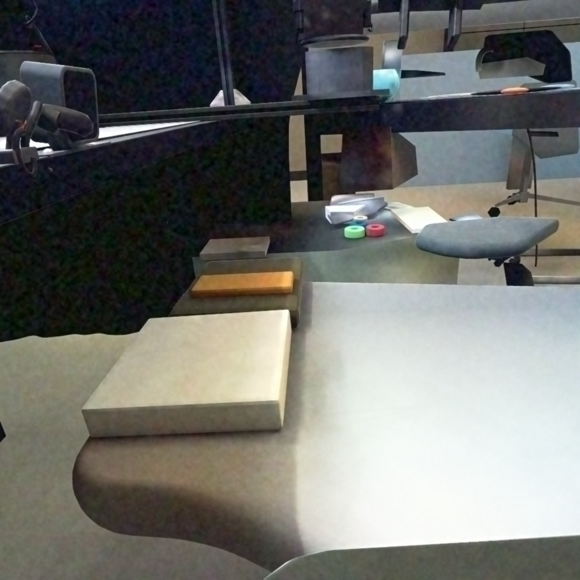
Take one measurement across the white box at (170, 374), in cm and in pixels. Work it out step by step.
Real size ~ 16.2 cm
Edges: (105, 377), (288, 369)
Apparent size = sqrt((288 - 105)**2 + (377 - 369)**2) = 183 px
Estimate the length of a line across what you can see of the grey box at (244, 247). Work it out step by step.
Real size ~ 11.7 cm
Edges: (202, 249), (268, 246)
Apparent size = sqrt((268 - 202)**2 + (249 - 246)**2) = 66 px
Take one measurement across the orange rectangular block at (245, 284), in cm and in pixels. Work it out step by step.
Real size ~ 12.2 cm
Edges: (193, 287), (292, 282)
Apparent size = sqrt((292 - 193)**2 + (287 - 282)**2) = 99 px
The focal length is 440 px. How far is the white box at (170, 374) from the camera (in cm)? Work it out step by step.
Depth = focal length * real size / apparent size = 440 * 16.2 / 183 = 39.0 cm
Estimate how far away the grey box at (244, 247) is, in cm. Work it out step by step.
Depth = focal length * real size / apparent size = 440 * 11.7 / 66 = 78.0 cm
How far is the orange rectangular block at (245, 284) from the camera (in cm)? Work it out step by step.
Depth = focal length * real size / apparent size = 440 * 12.2 / 99 = 54.2 cm
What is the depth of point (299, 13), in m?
0.635
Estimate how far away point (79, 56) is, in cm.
88.7
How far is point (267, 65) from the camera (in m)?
0.847
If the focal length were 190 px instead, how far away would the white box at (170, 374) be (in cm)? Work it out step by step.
Depth = focal length * real size / apparent size = 190 * 16.2 / 183 = 16.8 cm
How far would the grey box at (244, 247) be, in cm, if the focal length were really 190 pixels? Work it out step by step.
Depth = focal length * real size / apparent size = 190 * 11.7 / 66 = 33.7 cm
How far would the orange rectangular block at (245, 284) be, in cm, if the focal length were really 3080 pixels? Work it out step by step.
Depth = focal length * real size / apparent size = 3080 * 12.2 / 99 = 379.6 cm
